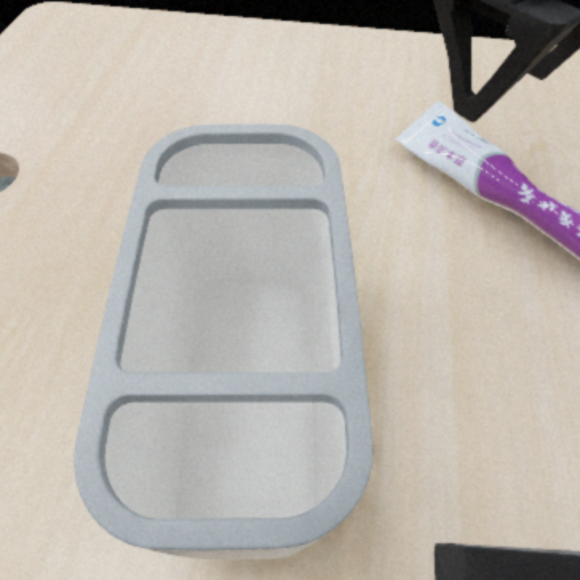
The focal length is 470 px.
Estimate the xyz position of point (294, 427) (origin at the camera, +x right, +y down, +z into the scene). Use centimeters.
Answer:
(0.2, 6.7, 23.7)

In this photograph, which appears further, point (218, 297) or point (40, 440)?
point (218, 297)

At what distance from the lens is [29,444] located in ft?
0.76

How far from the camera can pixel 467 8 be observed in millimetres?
227

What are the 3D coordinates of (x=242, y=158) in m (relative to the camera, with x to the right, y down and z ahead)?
(-0.022, -0.059, 0.207)

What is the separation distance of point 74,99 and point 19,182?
0.323ft

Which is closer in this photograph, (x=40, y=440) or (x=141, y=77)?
(x=40, y=440)

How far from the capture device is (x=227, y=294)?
0.911ft

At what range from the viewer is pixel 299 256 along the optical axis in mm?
256

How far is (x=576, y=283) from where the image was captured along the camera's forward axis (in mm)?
292

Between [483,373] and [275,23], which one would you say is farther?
[275,23]

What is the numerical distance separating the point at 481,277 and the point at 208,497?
200 millimetres

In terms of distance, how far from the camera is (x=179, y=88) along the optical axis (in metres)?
0.39

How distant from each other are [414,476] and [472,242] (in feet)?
0.51

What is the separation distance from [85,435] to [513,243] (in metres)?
0.28

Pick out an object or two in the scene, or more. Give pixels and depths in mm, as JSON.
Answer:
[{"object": "toothbrush holder", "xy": [224, 369], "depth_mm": 252}]

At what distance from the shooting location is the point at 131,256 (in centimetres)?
15.4

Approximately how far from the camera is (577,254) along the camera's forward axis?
28.5 cm
